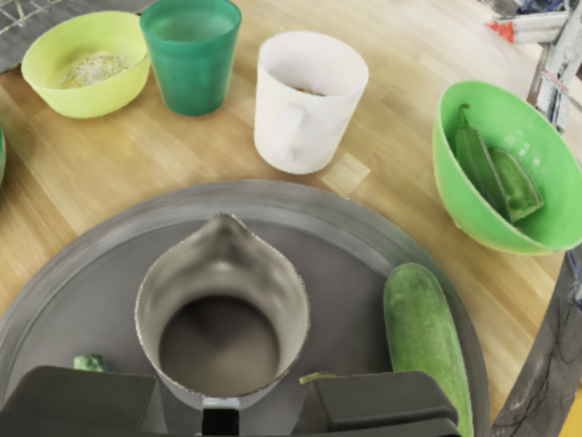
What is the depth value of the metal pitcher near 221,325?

Close to 217 mm.

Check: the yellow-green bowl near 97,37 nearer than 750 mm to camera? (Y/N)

Y.

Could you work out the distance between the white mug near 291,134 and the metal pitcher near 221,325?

That's roughly 119 mm.

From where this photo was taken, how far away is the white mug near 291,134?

I'd say 208 mm.

